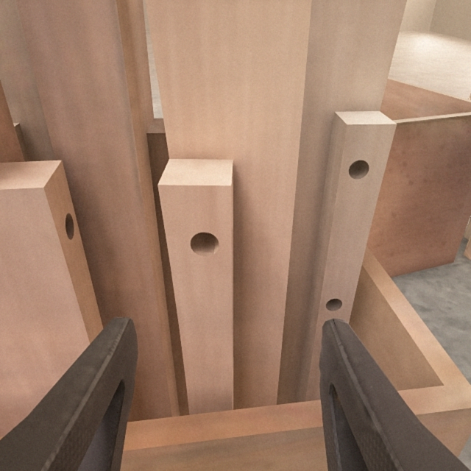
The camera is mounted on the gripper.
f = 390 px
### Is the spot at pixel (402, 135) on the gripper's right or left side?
right

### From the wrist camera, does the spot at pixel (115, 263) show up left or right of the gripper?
left

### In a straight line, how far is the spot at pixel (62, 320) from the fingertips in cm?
7.0

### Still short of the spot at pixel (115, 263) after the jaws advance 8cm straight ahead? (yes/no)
No

